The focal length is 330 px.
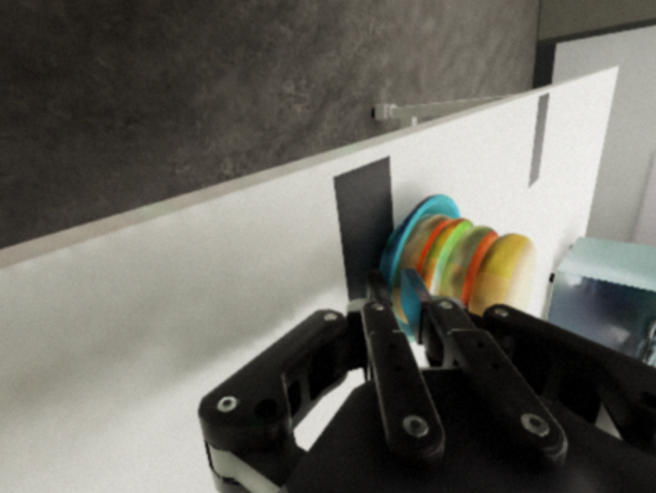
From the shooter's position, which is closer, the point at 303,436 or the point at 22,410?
the point at 22,410

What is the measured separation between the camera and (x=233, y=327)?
12.6 centimetres

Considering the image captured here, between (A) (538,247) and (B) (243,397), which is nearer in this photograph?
(B) (243,397)

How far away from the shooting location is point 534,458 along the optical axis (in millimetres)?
66

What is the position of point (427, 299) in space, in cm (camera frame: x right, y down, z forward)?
(4.1, 2.2, 13.4)

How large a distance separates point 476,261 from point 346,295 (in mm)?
68

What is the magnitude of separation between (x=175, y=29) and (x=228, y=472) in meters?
0.978

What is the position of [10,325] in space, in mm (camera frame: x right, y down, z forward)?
(-76, 19, 79)

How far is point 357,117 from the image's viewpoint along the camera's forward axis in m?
1.329

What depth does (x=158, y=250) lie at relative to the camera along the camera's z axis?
0.100 metres

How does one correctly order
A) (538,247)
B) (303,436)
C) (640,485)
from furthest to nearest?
(538,247) > (303,436) > (640,485)

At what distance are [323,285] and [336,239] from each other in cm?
2.3

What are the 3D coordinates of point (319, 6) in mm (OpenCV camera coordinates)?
(-27, -803, 1087)

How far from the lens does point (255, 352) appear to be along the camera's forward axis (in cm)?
13.7

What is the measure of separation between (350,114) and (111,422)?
4.385 feet

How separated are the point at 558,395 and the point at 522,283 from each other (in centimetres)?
6.8

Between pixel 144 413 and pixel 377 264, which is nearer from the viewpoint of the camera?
pixel 144 413

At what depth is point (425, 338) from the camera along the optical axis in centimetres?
13.3

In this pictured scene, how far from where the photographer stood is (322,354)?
12.0cm

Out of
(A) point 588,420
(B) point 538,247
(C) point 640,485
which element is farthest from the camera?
(B) point 538,247

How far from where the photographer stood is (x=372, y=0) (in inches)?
49.74

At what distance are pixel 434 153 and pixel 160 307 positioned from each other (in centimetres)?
18.7

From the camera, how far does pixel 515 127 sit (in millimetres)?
333
